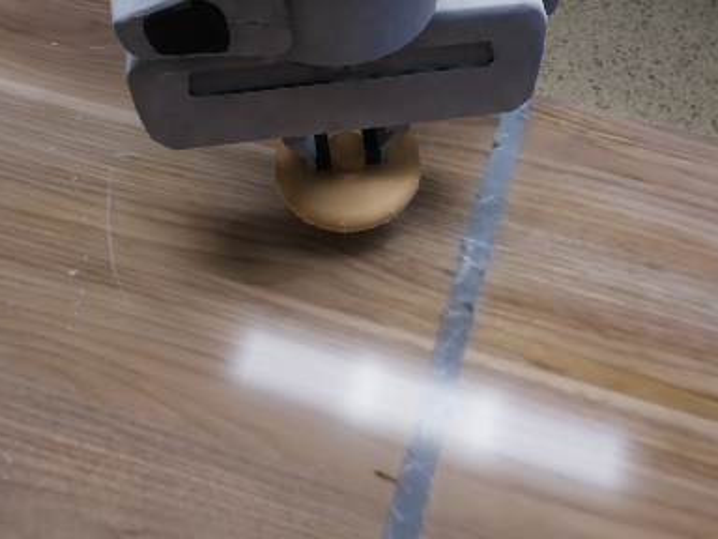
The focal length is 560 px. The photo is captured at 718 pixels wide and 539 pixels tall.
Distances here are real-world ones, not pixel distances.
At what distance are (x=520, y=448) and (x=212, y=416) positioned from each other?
0.180 metres

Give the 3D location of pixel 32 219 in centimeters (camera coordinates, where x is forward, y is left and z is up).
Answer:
(38.6, 22.2, 3.4)

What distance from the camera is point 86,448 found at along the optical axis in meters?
0.322

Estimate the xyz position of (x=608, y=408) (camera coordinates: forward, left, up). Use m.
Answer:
(0.326, -0.148, -0.083)

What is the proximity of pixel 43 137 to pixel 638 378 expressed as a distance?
0.440m

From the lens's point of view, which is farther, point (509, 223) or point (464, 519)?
point (509, 223)

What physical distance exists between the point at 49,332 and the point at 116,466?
0.098 meters

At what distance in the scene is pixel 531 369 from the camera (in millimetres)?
337

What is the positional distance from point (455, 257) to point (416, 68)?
14.1cm

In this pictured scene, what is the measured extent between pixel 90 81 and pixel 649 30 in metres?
1.709

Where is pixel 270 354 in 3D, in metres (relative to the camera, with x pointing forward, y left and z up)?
(0.343, 0.054, -0.052)

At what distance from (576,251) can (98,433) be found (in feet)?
1.044

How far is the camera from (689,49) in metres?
1.605

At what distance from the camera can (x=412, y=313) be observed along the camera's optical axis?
1.158 ft

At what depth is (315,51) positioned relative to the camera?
0.702 ft

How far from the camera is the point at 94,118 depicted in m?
0.422

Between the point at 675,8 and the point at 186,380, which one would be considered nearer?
the point at 186,380

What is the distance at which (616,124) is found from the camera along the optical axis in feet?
1.358

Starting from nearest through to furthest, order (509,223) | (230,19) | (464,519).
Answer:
(230,19) → (464,519) → (509,223)

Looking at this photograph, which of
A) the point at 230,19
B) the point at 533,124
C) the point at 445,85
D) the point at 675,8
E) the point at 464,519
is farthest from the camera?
the point at 675,8

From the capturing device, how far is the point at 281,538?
0.986 ft

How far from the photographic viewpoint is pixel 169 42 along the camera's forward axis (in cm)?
21.4

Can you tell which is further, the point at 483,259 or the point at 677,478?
the point at 483,259
